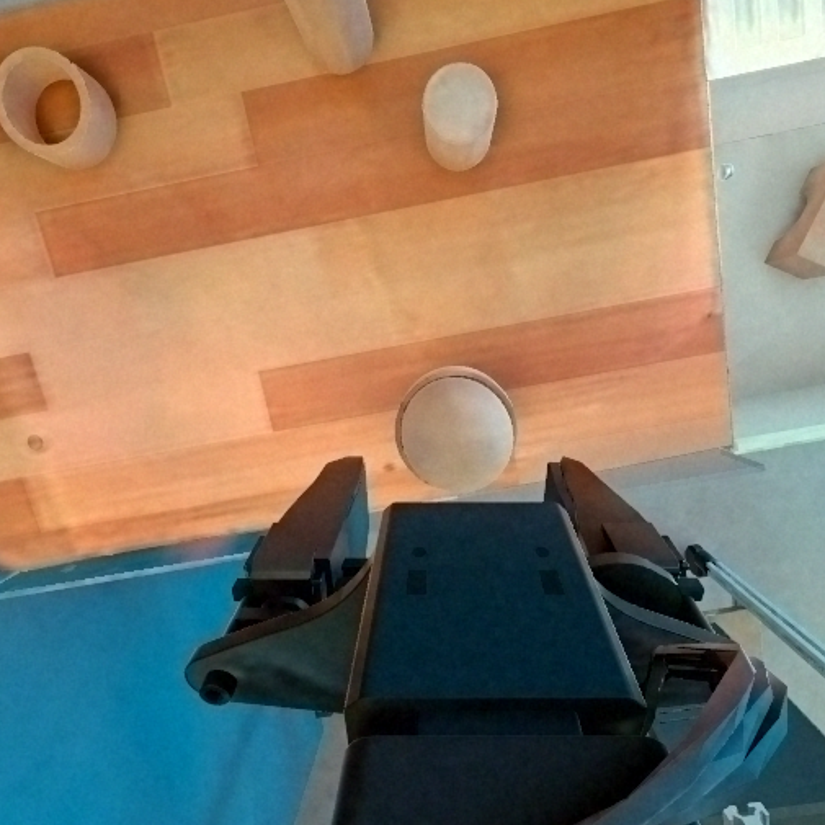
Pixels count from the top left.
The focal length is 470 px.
How broad is the short wooden cylinder at (454, 97)? Measure in mm.
27 mm

Estimate the camera's range to the short wooden cylinder at (454, 97). Measure in mm.
179 mm

what's the real distance the tall wooden cylinder at (348, 38) to the short wooden cylinder at (454, 97)
Measure in mm.
49 mm

